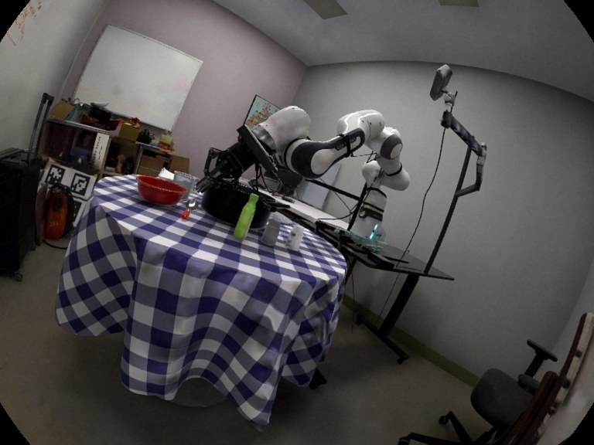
the red bowl @ (153, 192) camera depth: 544 millimetres
range to the white shaker @ (297, 231): 689 millimetres
depth order the green oil bottle @ (242, 231) vs the point at (28, 220) - farther: The point at (28, 220)
